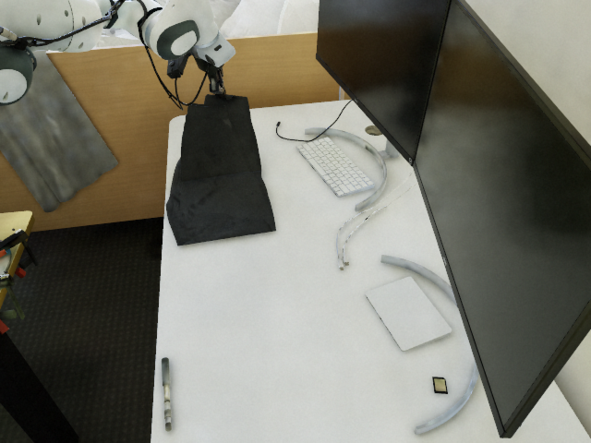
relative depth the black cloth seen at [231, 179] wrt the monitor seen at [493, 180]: 68.7 cm
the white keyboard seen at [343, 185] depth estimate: 131.7 cm
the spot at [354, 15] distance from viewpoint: 119.2 cm
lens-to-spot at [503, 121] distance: 62.1 cm
